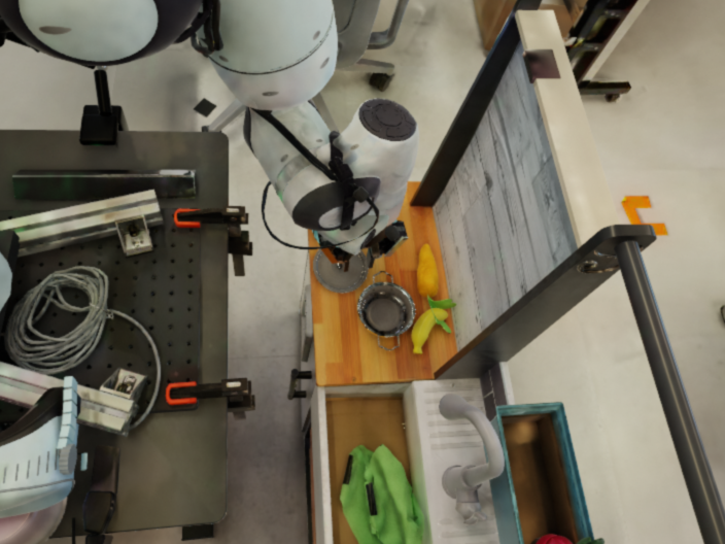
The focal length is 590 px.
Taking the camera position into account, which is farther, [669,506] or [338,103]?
[338,103]

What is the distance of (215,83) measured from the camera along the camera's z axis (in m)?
1.904

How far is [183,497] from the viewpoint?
0.736m

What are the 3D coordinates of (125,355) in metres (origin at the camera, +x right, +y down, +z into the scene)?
(-0.319, 0.113, 0.785)

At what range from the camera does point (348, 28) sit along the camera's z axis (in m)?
1.369

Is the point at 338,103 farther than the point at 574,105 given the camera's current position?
Yes

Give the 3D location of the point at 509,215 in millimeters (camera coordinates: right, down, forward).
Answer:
(203, -78, 813)

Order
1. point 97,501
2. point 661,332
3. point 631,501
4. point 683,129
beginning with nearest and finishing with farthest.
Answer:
point 661,332
point 97,501
point 631,501
point 683,129

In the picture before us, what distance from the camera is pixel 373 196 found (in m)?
0.685

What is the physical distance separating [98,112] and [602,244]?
0.794m

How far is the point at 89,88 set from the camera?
1823 millimetres

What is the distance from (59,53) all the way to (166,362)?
532 mm

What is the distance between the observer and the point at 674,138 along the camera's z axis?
210.9 cm

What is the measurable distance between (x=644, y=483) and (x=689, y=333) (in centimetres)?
49.3

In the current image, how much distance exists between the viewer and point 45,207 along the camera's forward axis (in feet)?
2.852

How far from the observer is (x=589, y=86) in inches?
80.51

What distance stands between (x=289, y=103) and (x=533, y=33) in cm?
37.1
